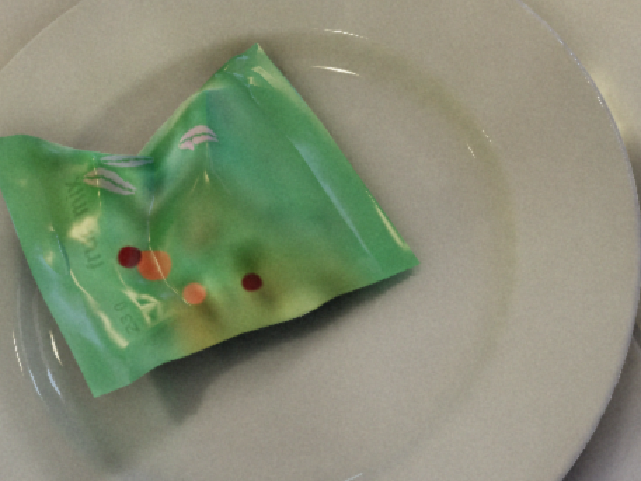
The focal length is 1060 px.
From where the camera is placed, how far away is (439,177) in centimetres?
30.9

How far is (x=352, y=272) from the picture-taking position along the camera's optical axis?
0.294 m

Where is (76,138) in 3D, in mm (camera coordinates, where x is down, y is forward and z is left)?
(-32, 332, 76)

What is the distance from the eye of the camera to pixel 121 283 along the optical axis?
287mm

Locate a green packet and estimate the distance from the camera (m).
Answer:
[166,218], 0.294 m

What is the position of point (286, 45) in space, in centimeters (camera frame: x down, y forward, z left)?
(-6.1, 33.2, 1.0)

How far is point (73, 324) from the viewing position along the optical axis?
11.02 inches

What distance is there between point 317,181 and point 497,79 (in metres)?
0.060

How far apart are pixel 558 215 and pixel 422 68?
64 millimetres

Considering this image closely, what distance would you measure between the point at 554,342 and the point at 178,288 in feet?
0.333

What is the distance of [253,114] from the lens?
1.033 ft

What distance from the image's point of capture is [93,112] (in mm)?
334

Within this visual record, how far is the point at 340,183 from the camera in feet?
1.014

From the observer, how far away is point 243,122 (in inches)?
12.09

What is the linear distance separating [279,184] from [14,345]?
9.0 cm
